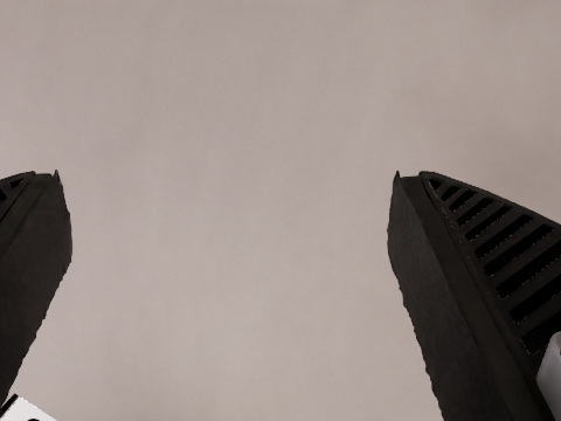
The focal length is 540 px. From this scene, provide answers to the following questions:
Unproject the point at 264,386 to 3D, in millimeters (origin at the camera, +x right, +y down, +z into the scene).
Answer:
(-8, 88, 274)

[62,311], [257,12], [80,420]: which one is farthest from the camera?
[80,420]

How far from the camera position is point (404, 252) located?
0.373 feet

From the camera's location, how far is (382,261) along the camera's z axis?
0.24 metres

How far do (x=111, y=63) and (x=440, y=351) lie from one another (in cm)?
17.9

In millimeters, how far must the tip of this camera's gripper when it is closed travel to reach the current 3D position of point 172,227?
125

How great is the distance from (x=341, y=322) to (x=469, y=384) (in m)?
0.18

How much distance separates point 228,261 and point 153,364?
0.07 metres

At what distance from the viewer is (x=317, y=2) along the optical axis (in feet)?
0.67

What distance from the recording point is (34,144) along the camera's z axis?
233mm

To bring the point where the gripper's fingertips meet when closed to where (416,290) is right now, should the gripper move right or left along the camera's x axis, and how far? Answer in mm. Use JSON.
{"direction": "right", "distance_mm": 38}

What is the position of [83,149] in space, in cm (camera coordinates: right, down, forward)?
(-8.4, -2.6, 23.2)

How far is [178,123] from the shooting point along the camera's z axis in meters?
0.23

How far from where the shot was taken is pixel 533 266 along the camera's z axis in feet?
0.30

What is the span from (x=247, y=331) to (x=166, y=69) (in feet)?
0.41

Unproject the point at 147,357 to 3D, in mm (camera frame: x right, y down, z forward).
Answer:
(-66, 73, 271)

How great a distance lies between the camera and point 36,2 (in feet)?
0.69

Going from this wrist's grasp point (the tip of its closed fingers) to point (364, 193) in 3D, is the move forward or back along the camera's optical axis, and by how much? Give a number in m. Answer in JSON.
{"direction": "forward", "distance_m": 0.108}

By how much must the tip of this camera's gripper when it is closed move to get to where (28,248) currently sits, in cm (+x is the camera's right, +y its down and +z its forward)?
(-3.6, 0.6, -2.3)

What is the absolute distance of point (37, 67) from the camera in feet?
0.72

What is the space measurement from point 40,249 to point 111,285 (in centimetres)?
15.5

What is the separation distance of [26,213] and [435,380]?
0.08m

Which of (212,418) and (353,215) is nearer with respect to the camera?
(353,215)

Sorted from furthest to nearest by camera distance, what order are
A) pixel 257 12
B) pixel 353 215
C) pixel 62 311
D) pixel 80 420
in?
1. pixel 80 420
2. pixel 62 311
3. pixel 353 215
4. pixel 257 12

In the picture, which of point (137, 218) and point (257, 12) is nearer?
point (257, 12)

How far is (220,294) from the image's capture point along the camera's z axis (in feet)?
0.84

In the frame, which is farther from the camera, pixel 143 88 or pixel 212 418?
pixel 212 418
